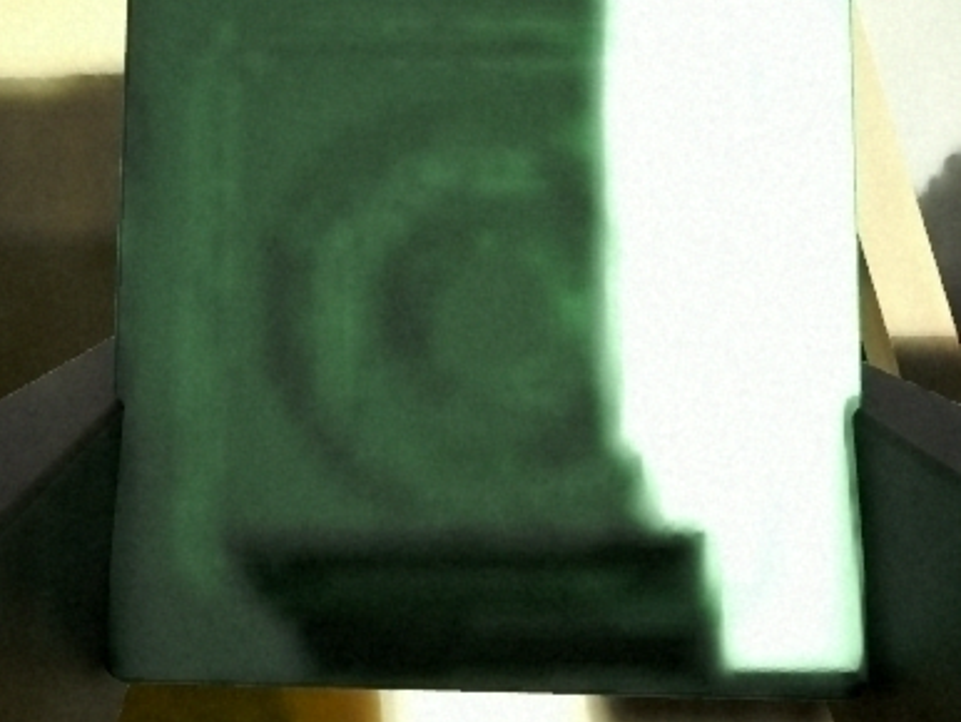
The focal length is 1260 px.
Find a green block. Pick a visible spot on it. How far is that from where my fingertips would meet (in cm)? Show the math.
Where the fingertips would meet: pixel (437, 388), depth ≈ 11.1 cm
Green block: pixel (519, 267), depth ≈ 9.0 cm
Forward = object depth − fingertip depth = 9.0 − 11.1 = -2.1 cm
Right of the fingertips ≈ 0.4 cm
Down from the fingertips ≈ -1.0 cm
Distance = √(forward² + right² + down²) = √((-2.1)² + 0.4² + (-1.0)²) = 2.4 cm
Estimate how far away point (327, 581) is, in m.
0.088
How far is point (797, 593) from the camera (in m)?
0.086
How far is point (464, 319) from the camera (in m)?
0.089
